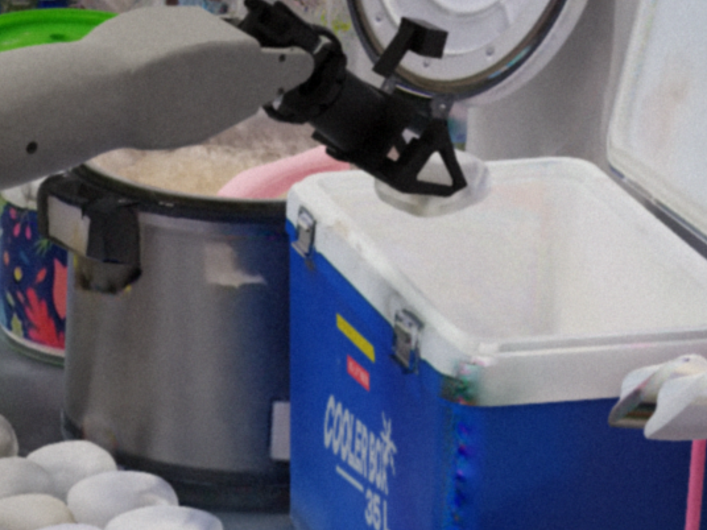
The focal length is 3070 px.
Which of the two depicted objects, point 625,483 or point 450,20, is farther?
point 450,20

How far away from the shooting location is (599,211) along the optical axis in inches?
113.91

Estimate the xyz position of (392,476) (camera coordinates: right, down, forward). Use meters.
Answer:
(0.034, 0.183, 2.646)

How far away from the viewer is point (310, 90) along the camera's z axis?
2585 millimetres

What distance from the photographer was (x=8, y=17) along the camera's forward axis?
145.19 inches

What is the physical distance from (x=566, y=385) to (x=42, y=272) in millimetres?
992

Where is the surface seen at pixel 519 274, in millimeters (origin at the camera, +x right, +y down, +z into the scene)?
(161, 10, 2985)

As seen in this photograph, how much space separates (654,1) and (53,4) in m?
1.106

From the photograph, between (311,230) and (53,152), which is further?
(311,230)

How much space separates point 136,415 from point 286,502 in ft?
0.566

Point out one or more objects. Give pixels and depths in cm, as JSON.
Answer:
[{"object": "large round rice container", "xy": [128, 157], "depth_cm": 320.8}]

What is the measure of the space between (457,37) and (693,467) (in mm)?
827

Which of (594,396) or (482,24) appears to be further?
(482,24)

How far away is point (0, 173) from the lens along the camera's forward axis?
7.708ft

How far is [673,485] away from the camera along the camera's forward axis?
101.21 inches

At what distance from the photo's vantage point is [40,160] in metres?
2.366

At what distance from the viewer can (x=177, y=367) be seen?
2.999 metres

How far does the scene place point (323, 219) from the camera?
280.0 cm
